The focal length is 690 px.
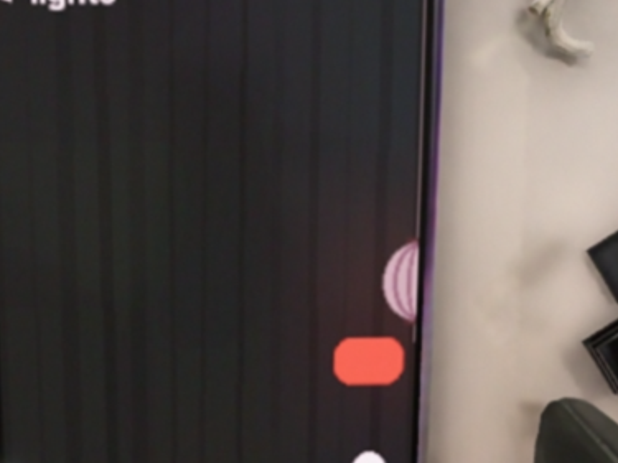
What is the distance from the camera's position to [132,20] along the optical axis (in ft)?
0.320

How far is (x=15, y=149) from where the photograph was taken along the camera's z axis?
0.321 ft

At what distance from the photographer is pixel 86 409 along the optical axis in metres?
0.106

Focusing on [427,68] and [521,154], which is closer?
[427,68]

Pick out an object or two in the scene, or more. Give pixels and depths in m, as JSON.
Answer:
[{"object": "black smartphone", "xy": [266, 114], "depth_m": 0.103}]

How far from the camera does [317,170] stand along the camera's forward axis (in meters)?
0.106

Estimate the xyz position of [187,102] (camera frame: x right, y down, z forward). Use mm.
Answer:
(-18, -19, 101)

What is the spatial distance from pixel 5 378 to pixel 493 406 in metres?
0.086

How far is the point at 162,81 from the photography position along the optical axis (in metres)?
0.100

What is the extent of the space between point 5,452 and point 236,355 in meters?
0.040

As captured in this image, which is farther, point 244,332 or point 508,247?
point 508,247

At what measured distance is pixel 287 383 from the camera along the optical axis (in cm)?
11.0

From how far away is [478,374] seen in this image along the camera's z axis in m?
0.131

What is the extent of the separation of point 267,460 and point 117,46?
0.069 metres

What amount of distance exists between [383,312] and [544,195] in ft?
0.134

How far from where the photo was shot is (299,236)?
0.107m

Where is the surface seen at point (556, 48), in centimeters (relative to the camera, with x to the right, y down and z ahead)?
(4.3, -3.2, 12.6)
